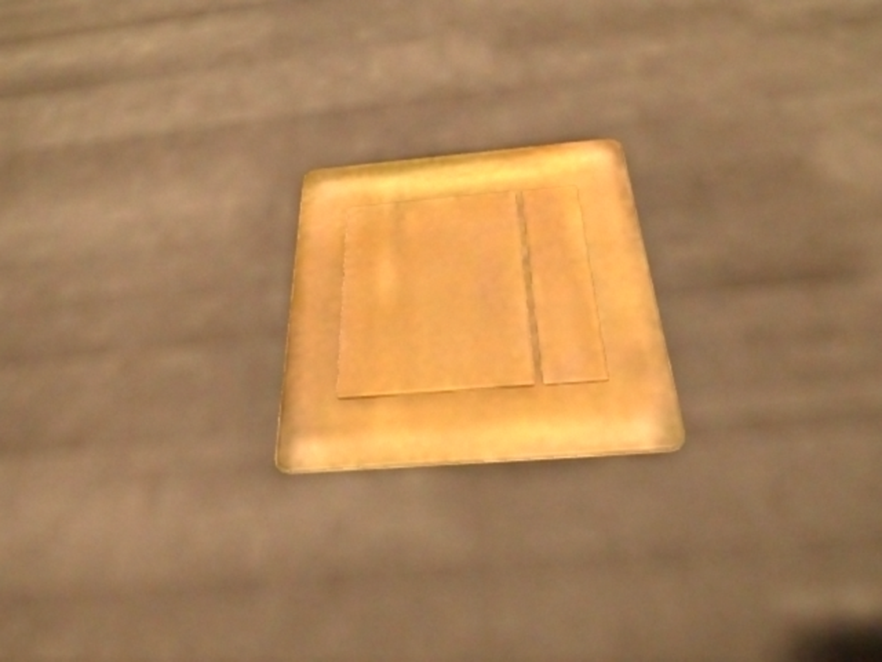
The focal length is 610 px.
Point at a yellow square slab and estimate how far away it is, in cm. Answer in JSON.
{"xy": [623, 291], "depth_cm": 19.8}
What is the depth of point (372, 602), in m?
0.167
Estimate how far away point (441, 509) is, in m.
0.176
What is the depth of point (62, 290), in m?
0.230
